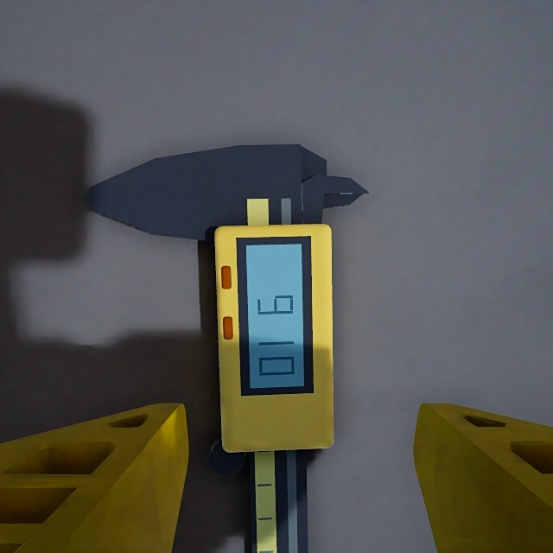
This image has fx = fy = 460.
- Let me know the depth of the yellow digital caliper seen at (257, 315).
- The distance between the lens and the yellow digital caliper seen at (257, 315) is 11.7 cm.
- What distance separates pixel (150, 505) from the camera?
- The distance between the lens and pixel (150, 505) is 6.8 cm.
- how far between pixel (445, 488) and the yellow digital caliper seen at (257, 315)
- The 3D distance between pixel (445, 488) and the yellow digital caliper seen at (257, 315) comes to 5.8 cm.
- what's the gap in depth from pixel (445, 488) to pixel (268, 175)
- With pixel (445, 488) set to zero depth, pixel (268, 175) sits at 4.4 cm.
- Of the two, pixel (294, 544) and pixel (166, 495), which one is farther back?
- When pixel (294, 544) and pixel (166, 495) are compared by camera distance, the farther is pixel (294, 544).
- What depth would a depth sensor at the camera report for pixel (433, 523)?
- The range from the camera to pixel (433, 523) is 8.2 cm.
- Compute the depth of pixel (151, 441) in camera coordinates.
- The estimated depth of pixel (151, 441) from the camera is 6.8 cm.
- From pixel (268, 175), how far is pixel (150, 505)?
- Taking depth into account, pixel (268, 175) and pixel (150, 505) are 8.2 cm apart.
